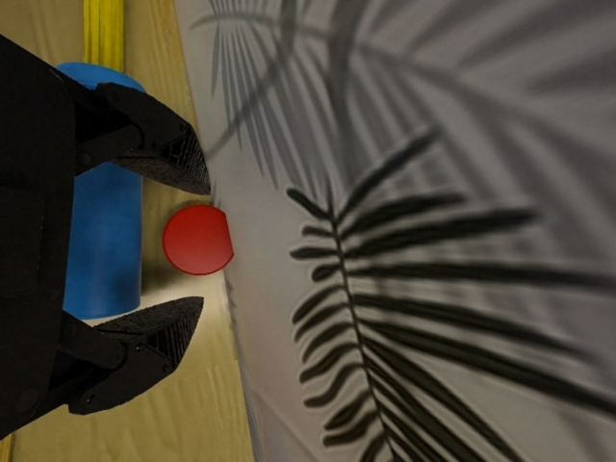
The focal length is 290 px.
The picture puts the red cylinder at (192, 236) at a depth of 8.5 in.
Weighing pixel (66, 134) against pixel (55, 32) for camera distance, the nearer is pixel (66, 134).
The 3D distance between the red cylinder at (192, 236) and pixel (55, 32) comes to 7.1 in.
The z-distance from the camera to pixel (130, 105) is 4.2 in.
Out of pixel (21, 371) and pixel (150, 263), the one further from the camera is pixel (150, 263).
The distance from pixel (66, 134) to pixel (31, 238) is 1.0 in.
